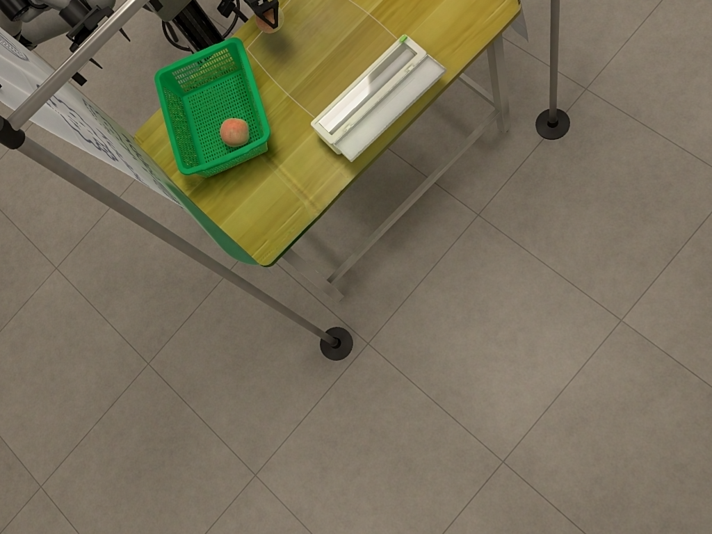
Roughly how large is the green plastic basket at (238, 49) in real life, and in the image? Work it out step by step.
True span ≈ 34.1 cm
Endpoints: (194, 53), (230, 167)
Span in pixels = √((230 − 194)² + (167 − 53)²) = 120 px
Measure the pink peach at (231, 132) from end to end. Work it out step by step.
True span ≈ 7.8 cm
Endpoints: (219, 132), (248, 132)
Span in pixels = 248 − 219 = 29 px
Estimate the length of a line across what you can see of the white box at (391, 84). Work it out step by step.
True span ≈ 35.2 cm
Endpoints: (328, 145), (426, 52)
Span in pixels = √((426 − 328)² + (145 − 52)²) = 135 px
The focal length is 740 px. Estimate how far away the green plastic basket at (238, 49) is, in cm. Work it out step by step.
Distance from the camera = focal length × true span ÷ span in pixels = 740 × 34.1 ÷ 120 = 210.3 cm
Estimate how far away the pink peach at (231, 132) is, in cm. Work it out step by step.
Distance from the camera = focal length × true span ÷ span in pixels = 740 × 7.8 ÷ 29 = 199.0 cm
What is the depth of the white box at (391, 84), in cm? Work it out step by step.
Distance from the camera = focal length × true span ÷ span in pixels = 740 × 35.2 ÷ 135 = 192.9 cm
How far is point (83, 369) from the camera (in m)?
2.840
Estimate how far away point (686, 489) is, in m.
2.236
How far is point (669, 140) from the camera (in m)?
2.532
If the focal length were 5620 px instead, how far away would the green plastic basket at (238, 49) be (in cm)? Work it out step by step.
Distance from the camera = focal length × true span ÷ span in pixels = 5620 × 34.1 ÷ 120 = 1597.0 cm
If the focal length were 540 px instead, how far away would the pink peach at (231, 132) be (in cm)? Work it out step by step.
Distance from the camera = focal length × true span ÷ span in pixels = 540 × 7.8 ÷ 29 = 145.2 cm
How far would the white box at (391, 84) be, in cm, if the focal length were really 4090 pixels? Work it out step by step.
Distance from the camera = focal length × true span ÷ span in pixels = 4090 × 35.2 ÷ 135 = 1066.4 cm
